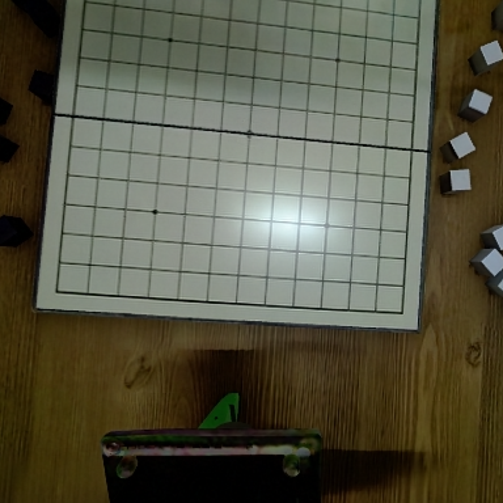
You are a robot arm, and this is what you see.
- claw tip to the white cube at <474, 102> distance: 7 in
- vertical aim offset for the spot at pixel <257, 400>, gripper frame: 1 in down
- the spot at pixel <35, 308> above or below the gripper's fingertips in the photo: Above
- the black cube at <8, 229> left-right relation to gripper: Left
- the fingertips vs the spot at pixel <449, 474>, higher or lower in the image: Higher
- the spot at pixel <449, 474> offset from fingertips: 4 in right, then 3 in down, then 0 in forward
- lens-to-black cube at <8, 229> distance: 6 in
